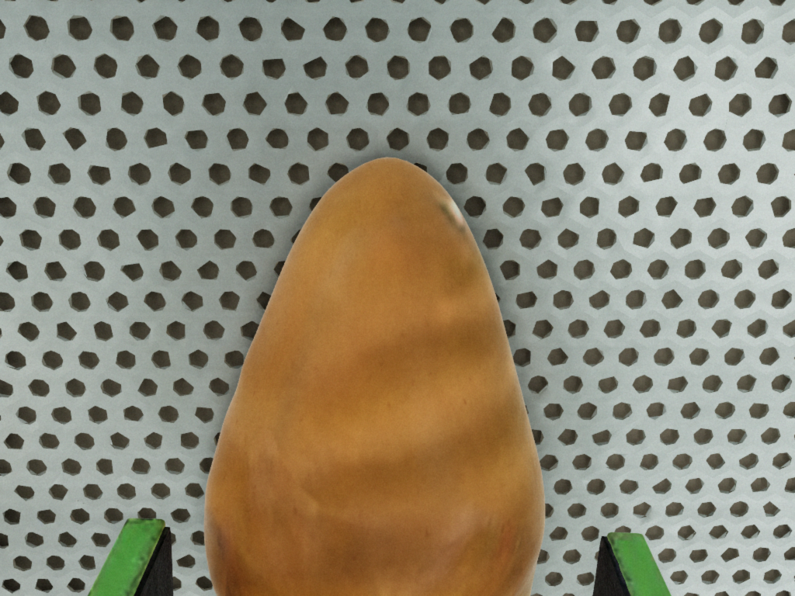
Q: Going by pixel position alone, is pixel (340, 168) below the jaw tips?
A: no
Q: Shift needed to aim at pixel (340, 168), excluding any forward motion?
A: 0.9 centimetres left, 7.1 centimetres up
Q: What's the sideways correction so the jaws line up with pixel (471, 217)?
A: 1.9 centimetres right
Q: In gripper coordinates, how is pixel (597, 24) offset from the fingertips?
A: 4.2 centimetres right, 9.9 centimetres up, 2.6 centimetres forward
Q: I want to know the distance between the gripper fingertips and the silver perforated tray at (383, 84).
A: 9.2 centimetres
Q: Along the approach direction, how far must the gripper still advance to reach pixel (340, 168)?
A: 2.7 centimetres
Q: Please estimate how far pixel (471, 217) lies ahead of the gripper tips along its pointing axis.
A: 2.6 centimetres
